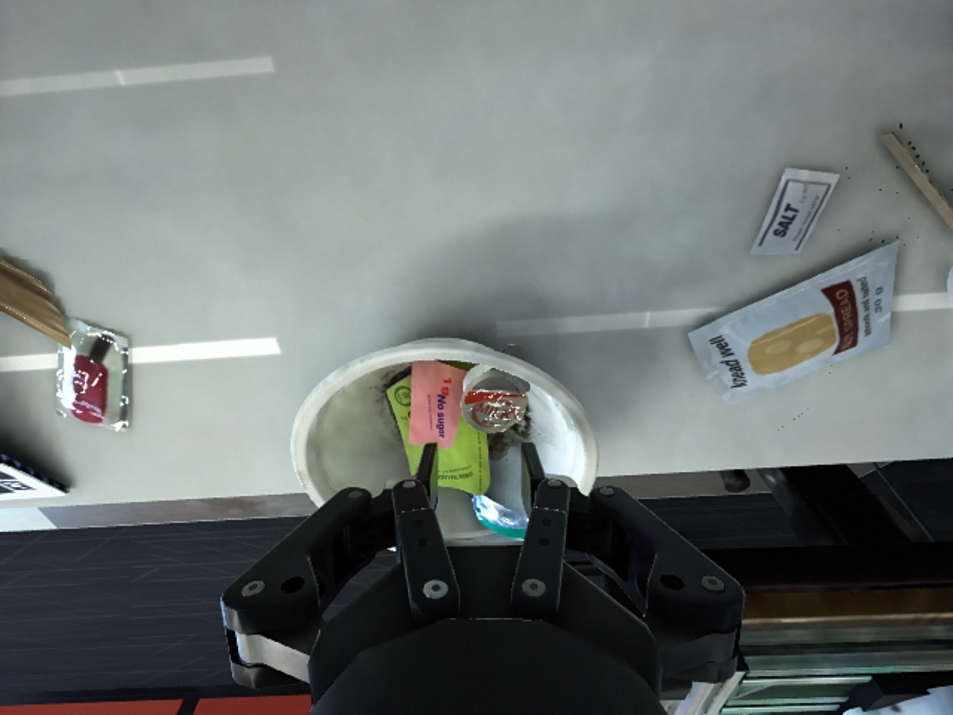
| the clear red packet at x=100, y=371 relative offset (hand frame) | Left by 21.4cm, up by 3.2cm, forward by 4.6cm. |
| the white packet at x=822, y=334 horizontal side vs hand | Right. |
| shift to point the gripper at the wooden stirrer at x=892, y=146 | Right by 17.5cm, up by 14.1cm. |
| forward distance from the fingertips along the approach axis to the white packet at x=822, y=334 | 3.6cm. |
